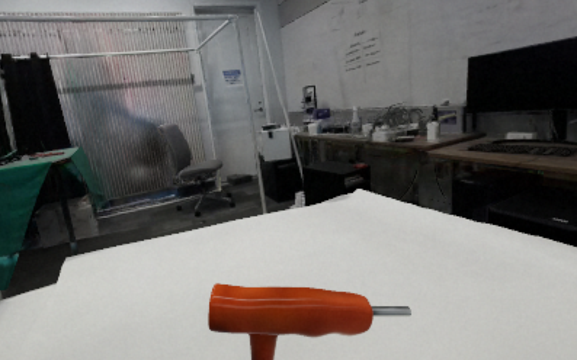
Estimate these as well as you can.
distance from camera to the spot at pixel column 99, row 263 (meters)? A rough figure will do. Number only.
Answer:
0.49
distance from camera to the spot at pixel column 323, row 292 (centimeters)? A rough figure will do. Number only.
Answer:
14
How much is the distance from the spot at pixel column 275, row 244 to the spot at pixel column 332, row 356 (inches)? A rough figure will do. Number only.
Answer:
9
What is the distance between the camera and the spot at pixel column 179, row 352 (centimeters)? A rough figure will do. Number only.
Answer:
31
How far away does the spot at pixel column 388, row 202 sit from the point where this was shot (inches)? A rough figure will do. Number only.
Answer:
25
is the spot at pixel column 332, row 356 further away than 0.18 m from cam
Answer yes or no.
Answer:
yes
